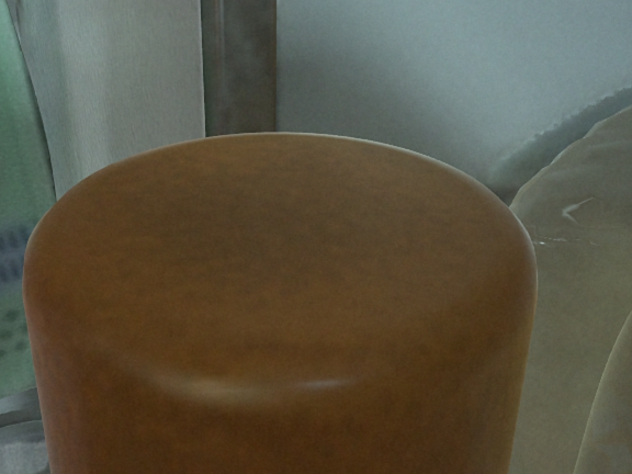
**I want to know how far the spot at 173,187 is from the camera. In cm, please. A rough figure will do. Number only.**
5

**In three-dimensional space, how far apart are the spot at 31,176 and the spot at 409,227 in cm? A rough figure will do. Number only.**
40

**Relative to the spot at 225,214, how far back does the spot at 14,148 sit in cm? A rough figure will do. Number only.**
35

**the depth at the spot at 409,227 in cm? A rough figure will do. Number only.**
5

**So how far away from us is the spot at 352,191 in this picture in cm? A rough figure will do. Number only.**
5

**the depth at the spot at 31,176 in cm? A rough figure will do. Number only.**
41

